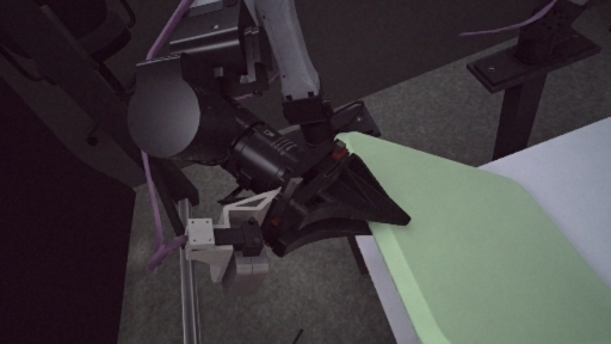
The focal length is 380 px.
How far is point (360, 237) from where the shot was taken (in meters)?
0.636

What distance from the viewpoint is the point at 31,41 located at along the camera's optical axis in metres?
1.020

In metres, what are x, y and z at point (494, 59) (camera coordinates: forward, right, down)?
(0.783, 0.392, -0.234)

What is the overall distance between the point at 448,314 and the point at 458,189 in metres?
0.209

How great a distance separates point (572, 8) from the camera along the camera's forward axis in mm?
635

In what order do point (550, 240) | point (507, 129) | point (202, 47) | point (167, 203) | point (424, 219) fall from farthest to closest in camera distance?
point (167, 203)
point (507, 129)
point (550, 240)
point (424, 219)
point (202, 47)

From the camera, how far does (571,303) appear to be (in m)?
0.400

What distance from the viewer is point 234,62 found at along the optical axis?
0.327 meters

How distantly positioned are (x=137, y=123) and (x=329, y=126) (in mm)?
513

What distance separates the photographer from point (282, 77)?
2.052 feet

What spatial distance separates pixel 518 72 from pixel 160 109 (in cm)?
72.8

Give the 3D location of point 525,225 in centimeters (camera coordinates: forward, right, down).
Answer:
(48.8, 28.5, 6.9)

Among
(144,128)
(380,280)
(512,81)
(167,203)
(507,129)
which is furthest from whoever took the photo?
(167,203)

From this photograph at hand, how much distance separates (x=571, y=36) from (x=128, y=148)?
133.2cm

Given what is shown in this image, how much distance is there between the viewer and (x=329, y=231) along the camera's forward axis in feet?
1.070

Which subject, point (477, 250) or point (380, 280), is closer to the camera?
point (477, 250)

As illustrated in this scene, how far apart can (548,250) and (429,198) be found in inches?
7.62

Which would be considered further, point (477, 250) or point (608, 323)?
point (608, 323)

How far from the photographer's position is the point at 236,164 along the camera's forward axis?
0.322 metres

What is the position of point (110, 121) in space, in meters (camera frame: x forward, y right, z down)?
(1.259, -0.651, -0.169)

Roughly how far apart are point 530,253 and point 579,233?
17.7cm

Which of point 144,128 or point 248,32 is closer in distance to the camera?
point 144,128

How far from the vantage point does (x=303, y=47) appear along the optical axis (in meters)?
0.609
